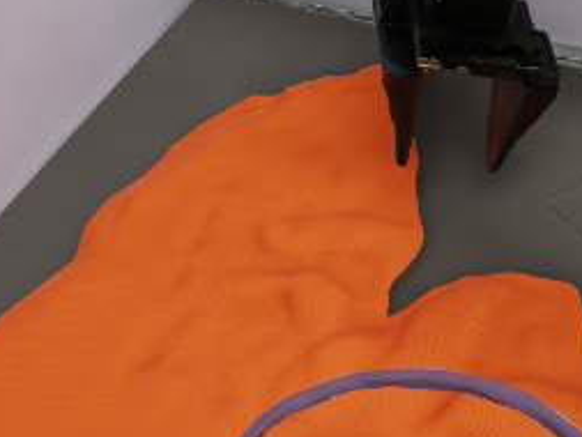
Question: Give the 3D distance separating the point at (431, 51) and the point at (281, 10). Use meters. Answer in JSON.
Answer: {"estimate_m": 0.310}

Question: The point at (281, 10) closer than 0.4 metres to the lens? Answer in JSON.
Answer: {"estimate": false}

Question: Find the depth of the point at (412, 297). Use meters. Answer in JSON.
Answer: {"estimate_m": 0.638}

